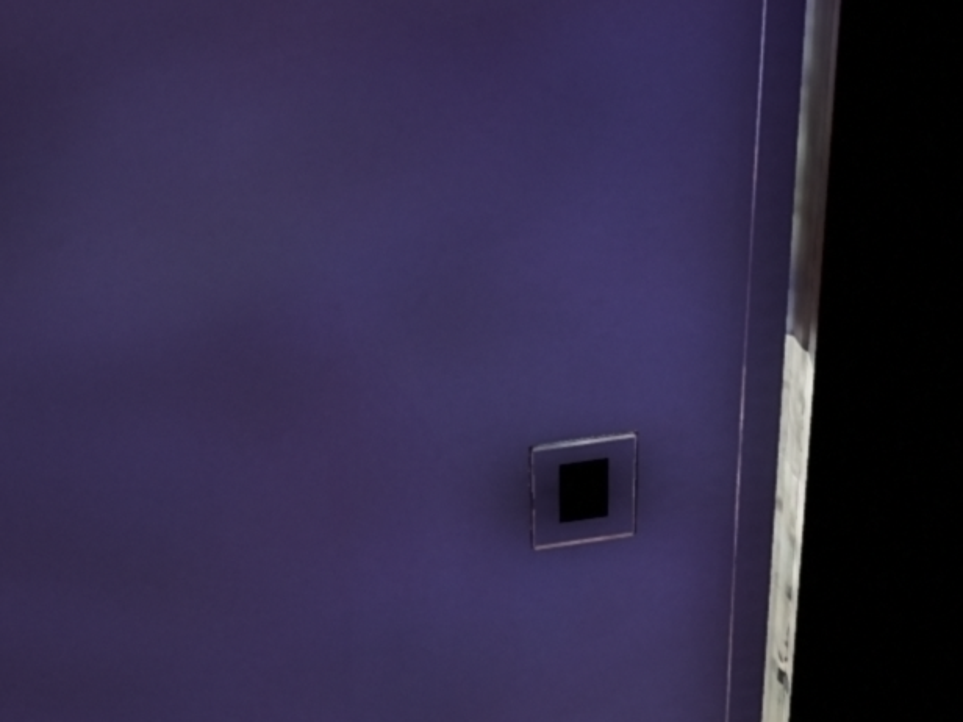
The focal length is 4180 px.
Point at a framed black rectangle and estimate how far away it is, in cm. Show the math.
Position in the image: (587, 502)
Opposite edges: (559, 490), (608, 490)
Apparent size = 608 - 559 = 49 px
Actual size ≈ 3.7 cm
Distance from the camera = focal length × actual size / apparent size = 4180 × 3.7 / 49 = 315.6 cm
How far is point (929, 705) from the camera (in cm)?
328.6
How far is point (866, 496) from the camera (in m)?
3.043
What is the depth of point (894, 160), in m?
2.744
